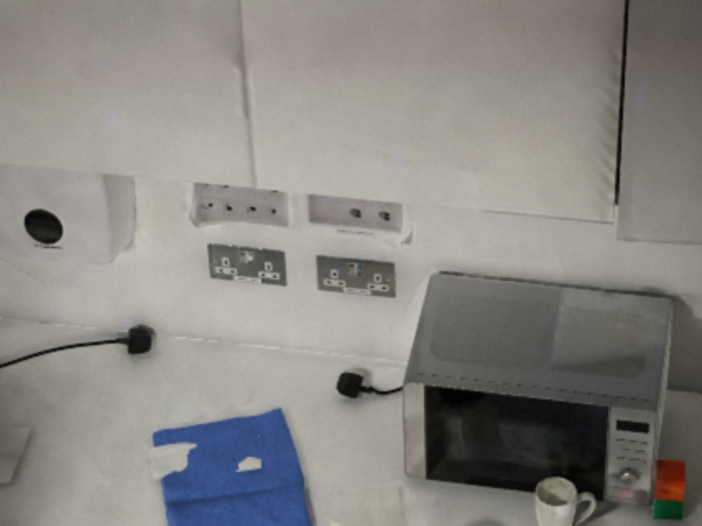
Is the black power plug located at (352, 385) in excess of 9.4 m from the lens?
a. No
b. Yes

a

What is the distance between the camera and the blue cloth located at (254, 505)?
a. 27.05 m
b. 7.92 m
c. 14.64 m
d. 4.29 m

d

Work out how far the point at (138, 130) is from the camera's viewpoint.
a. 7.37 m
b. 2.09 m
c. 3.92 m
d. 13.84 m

c

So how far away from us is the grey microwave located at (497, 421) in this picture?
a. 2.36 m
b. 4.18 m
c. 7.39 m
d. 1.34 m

b

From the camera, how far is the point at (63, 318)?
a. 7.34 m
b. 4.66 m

b

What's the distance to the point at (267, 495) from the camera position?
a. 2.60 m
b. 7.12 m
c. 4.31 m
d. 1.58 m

c

